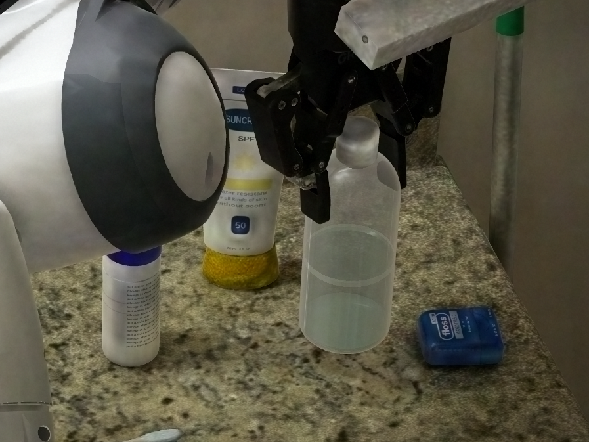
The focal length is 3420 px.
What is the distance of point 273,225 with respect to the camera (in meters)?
2.218

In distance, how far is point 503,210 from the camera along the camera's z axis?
231.2 cm

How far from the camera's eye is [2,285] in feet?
4.815

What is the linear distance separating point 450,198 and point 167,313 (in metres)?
0.234

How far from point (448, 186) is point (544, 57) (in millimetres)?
110

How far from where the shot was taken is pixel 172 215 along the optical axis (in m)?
1.520

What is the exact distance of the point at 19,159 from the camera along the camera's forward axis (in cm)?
151.5

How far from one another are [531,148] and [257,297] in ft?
0.883

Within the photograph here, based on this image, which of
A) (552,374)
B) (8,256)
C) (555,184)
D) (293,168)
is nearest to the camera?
(8,256)

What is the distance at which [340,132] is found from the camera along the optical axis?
206.4cm

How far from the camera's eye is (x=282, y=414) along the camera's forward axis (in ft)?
7.032

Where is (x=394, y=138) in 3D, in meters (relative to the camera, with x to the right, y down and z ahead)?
(0.062, -0.051, 2.111)

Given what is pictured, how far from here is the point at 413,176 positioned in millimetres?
2346

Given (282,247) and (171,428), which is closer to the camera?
(171,428)

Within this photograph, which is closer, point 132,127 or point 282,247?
point 132,127

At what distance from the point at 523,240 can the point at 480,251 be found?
16.4 centimetres

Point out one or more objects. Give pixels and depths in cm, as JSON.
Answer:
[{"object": "white bottle", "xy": [129, 294], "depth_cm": 213.1}, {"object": "blue floss box", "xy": [449, 333], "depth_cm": 218.6}, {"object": "clear plastic bottle", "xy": [354, 313], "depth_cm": 214.1}]

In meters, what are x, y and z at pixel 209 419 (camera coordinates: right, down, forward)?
(-0.053, 0.124, 2.134)
